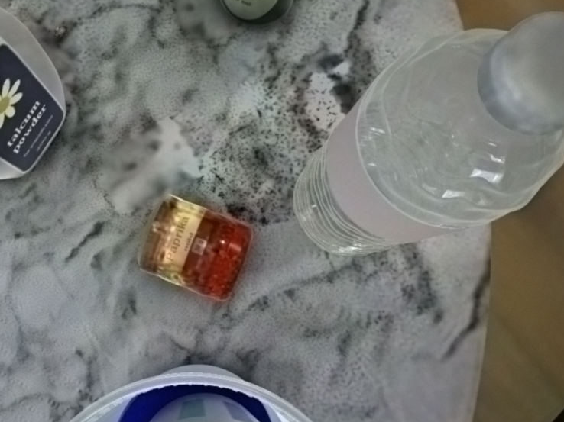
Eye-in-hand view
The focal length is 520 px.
(1) To pick up the small jar near x=196, y=236, how wide is it across, in centimetres? Tell me briefly.
Solution: About 4.3 centimetres.
(2) The small jar near x=196, y=236 — depth, in centimetres? Tell me briefly.
Solution: Roughly 26.8 centimetres.
